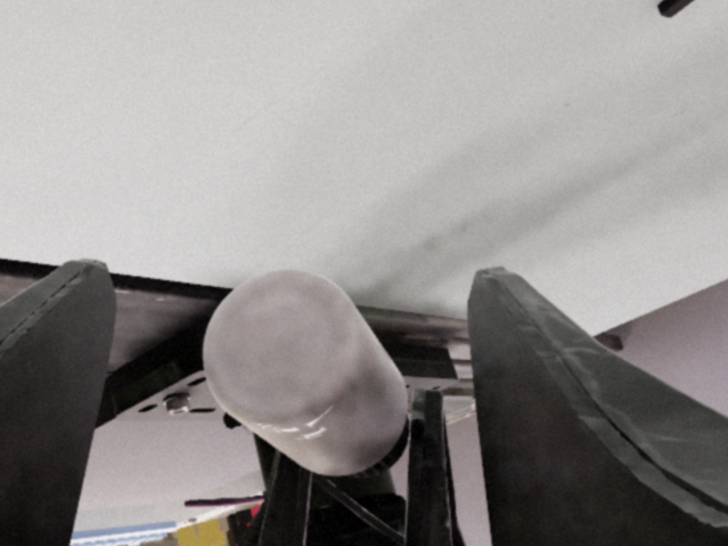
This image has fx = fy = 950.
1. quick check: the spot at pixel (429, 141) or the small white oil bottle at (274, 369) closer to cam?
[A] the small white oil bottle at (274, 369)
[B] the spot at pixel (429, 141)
A
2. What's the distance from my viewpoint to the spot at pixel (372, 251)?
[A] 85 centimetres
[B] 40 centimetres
B
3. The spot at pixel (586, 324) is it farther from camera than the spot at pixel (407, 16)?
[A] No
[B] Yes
B
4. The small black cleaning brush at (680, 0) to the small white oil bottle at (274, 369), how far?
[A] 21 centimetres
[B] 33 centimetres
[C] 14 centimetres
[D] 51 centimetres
A
